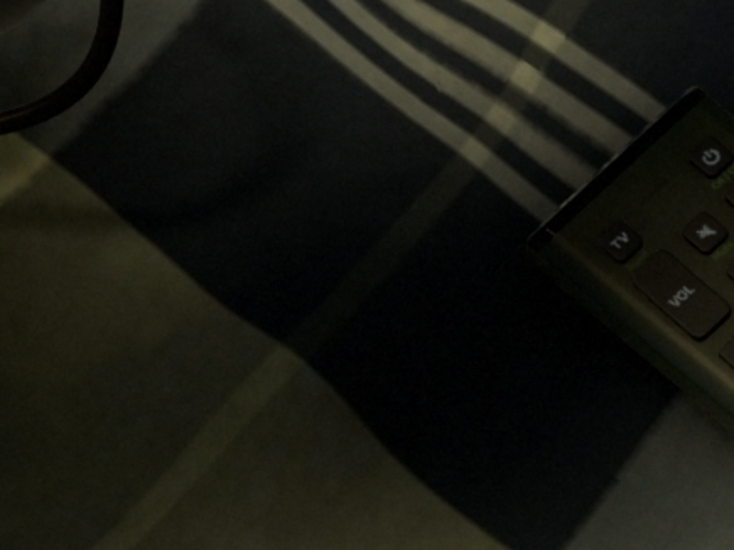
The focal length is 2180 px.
Operator: Can you tell how far pixel column 674, row 176 is from the camera, in cm? Reply in plain English.
Robot: 45.2cm.
Operator: Say the depth of pixel column 375, row 64. (in cm) Reply in plain English.
Robot: 50.8cm.
Operator: Is distance camera to pixel column 294, row 166 smaller than 70cm? Reply YES or NO.
Robot: YES
Operator: Could you estimate how far pixel column 483, row 218 is from the camera, in cm? Reply in plain English.
Robot: Approximately 48.6cm.
